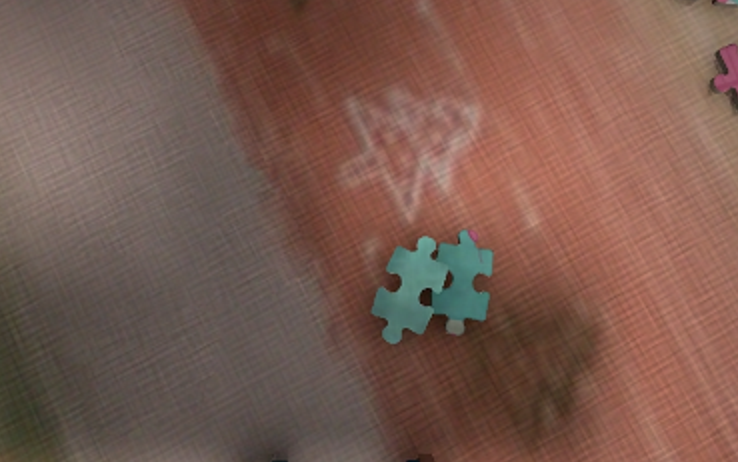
The real-world distance between point 113,41 and point 643,415 is approximately 0.184 m.
From where the picture was taken, point 113,41 is about 0.095 m away.
The z-distance from the camera to point 713,421 is 0.081 m.
The range from the camera to point 483,345 is 0.083 m.
The estimated distance from point 483,345 to point 127,195 is 0.108 m.
Relative to the camera, point 127,195 sits at a depth of 0.089 m.
